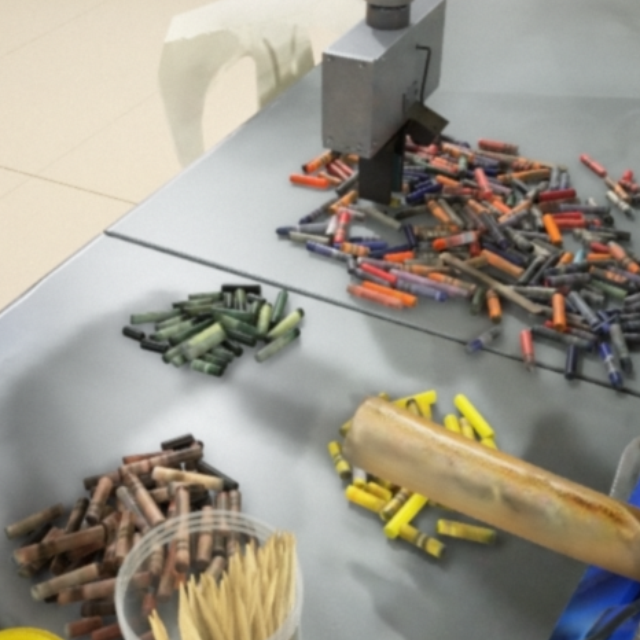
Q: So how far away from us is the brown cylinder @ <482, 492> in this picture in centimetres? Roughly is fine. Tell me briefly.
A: In this image, the depth of the brown cylinder @ <482, 492> is roughly 48 centimeters.
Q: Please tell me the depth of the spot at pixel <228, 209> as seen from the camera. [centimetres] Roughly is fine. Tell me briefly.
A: The camera sees the spot at pixel <228, 209> at a depth of 88 centimeters.
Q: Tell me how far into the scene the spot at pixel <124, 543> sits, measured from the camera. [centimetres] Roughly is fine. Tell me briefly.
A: From the viewpoint of this photo, the spot at pixel <124, 543> is 56 centimeters away.
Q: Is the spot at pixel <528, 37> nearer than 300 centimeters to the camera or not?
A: yes
